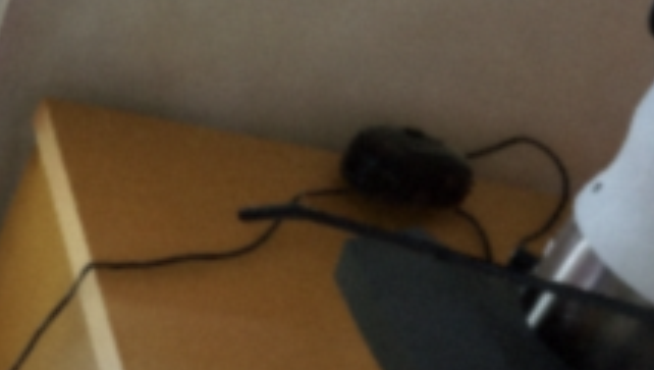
farther one between point (398, 181) and point (429, 316) = Point (398, 181)
est. distance point (398, 181) to point (429, 316) = 46 cm
point (579, 212) ↔ point (279, 59) distance = 50 cm
point (279, 59) to point (579, 212) depth separation = 47 cm
depth order point (652, 288) vs point (576, 157) - farther = Point (576, 157)
line length point (96, 74) to point (576, 157) = 45 cm
point (96, 74) camera range = 91 cm
